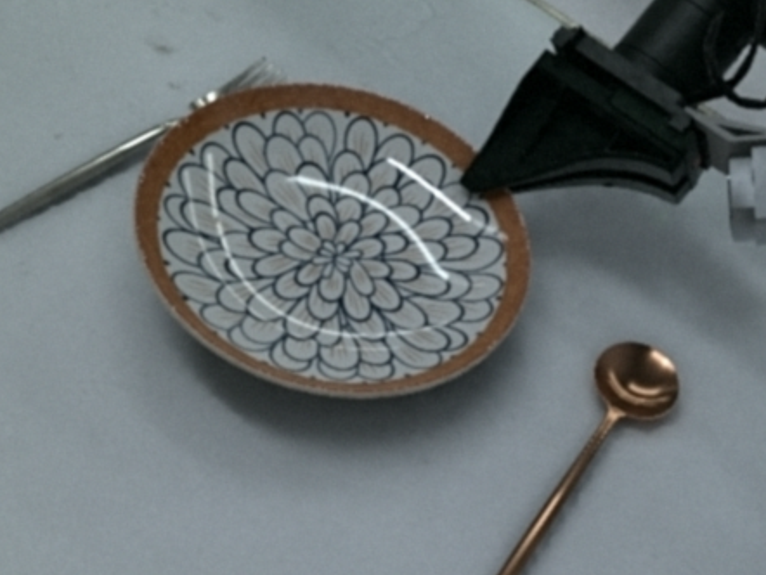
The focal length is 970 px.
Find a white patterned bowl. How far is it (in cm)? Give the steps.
Pixel: (288, 201)
Edges: (138, 176), (523, 304)
Size in pixels = √((523 - 138)² + (304 - 176)²) = 406 px
True size ≈ 19.8 cm
Depth = focal length × true size / size in pixels = 970 × 19.8 / 406 = 47.3 cm
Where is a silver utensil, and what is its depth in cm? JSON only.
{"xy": [59, 189], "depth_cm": 50.8}
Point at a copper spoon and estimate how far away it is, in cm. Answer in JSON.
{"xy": [638, 378], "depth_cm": 53.4}
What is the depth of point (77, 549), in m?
0.404
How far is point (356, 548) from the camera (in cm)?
43.5
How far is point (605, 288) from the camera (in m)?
0.574
